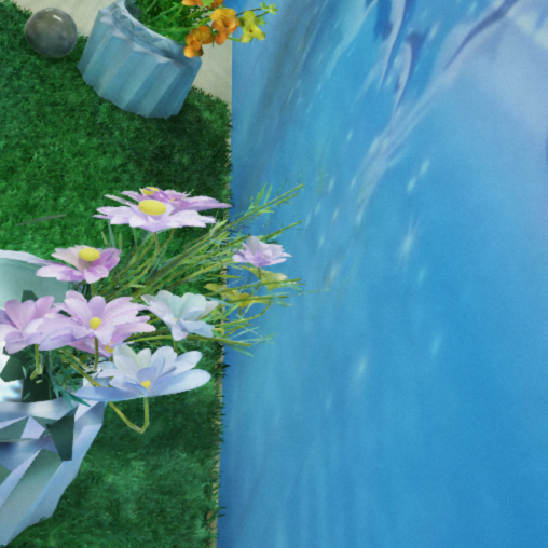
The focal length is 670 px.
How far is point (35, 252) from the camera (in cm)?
38.3
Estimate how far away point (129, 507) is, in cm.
29.6
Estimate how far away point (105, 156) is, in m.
0.491
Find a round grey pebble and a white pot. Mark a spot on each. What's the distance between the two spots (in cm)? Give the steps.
Round grey pebble: at (51, 28), depth ≈ 52.9 cm
White pot: at (150, 46), depth ≈ 53.0 cm
Difference across the image ≈ 7.9 cm
Depth difference = 53.0 - 52.9 = 0.1 cm
Distance = √(difference across the image² + depth difference²) = √(7.9² + 0.1²) = 7.9 cm
